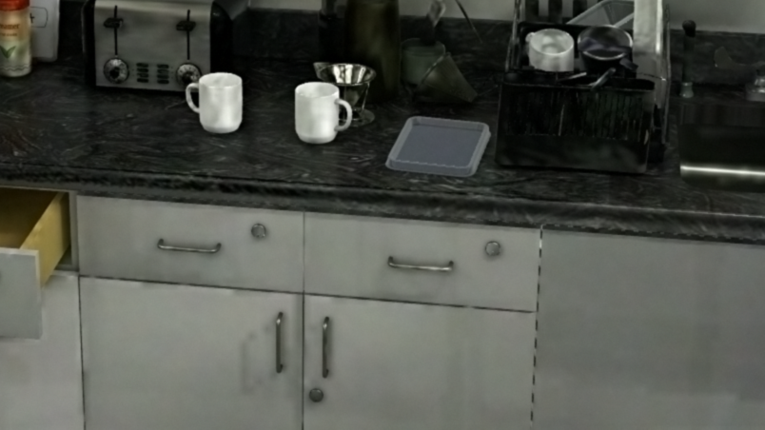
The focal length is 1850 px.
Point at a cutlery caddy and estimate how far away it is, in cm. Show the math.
Pixel: (534, 127)
Endpoints: (498, 111), (651, 121)
Span in the image = sqrt((651 - 498)^2 + (121 - 111)^2) = 153 px
Physical span ≈ 25.3 cm
Distance = focal length * physical span / span in the image = 1850 * 25.3 / 153 = 305.9 cm
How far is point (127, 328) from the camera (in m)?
3.280
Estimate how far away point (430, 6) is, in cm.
354.7
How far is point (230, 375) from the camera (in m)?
3.272
